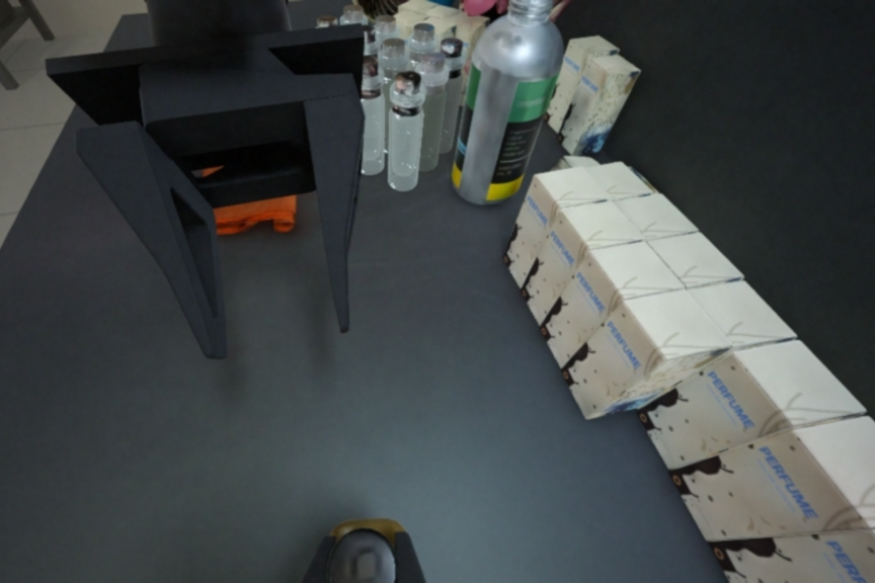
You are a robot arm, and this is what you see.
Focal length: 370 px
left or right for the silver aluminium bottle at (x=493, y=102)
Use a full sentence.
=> The side of the gripper that the silver aluminium bottle at (x=493, y=102) is on is the right.
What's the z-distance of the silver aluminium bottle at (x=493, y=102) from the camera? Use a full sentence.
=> The camera depth at the silver aluminium bottle at (x=493, y=102) is 29.9 cm.
